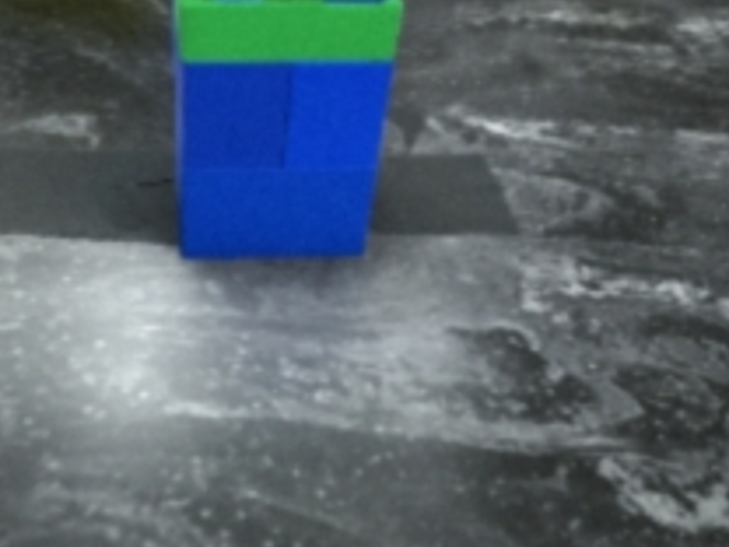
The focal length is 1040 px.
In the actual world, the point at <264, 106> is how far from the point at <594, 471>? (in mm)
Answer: 144 mm
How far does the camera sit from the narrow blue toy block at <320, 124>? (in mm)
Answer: 321 mm
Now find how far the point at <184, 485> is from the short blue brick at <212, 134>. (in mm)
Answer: 107 mm
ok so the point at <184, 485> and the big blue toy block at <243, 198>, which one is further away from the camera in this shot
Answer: the big blue toy block at <243, 198>
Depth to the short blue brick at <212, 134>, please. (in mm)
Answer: 317 mm
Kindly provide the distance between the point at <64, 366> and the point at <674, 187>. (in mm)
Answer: 243 mm
